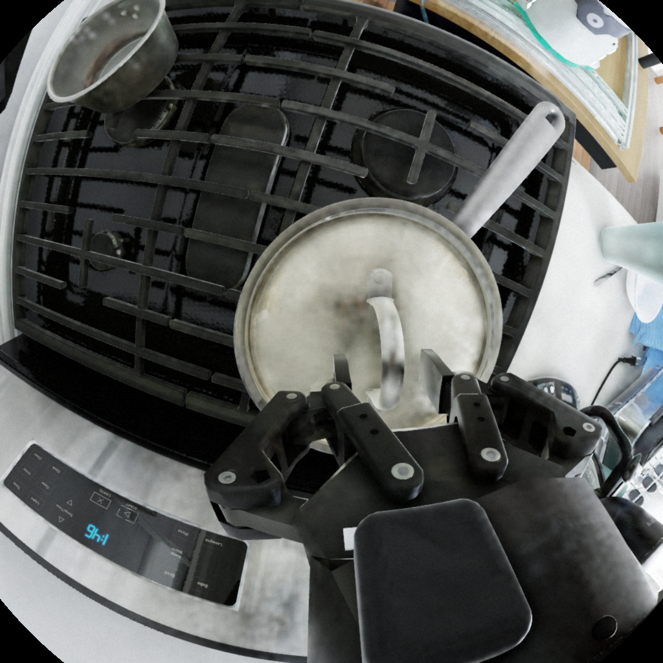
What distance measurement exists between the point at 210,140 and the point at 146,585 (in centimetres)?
40.1

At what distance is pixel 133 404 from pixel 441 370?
37.4 cm

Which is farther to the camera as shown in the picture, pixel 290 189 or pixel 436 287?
pixel 290 189

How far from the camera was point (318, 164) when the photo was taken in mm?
248

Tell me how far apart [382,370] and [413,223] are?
0.099m

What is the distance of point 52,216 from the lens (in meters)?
0.276

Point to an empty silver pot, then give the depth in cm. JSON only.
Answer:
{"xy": [143, 66], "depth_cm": 15.7}

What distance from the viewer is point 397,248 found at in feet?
0.581

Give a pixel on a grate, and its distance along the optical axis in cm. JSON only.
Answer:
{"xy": [18, 277], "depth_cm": 26.6}

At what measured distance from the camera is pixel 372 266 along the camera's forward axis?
17.8cm

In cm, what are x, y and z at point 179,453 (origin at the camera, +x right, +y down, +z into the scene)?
(-16.9, 13.6, 27.7)

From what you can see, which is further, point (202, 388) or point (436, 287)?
point (202, 388)

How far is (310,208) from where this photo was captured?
25.8 cm

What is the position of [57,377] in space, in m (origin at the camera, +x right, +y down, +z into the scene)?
(-0.394, 0.066, 0.288)

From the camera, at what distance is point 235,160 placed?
0.271 meters

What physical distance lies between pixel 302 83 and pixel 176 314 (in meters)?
0.335

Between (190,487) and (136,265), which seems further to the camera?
(136,265)

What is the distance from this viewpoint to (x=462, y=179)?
0.305 meters

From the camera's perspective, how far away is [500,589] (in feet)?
0.061
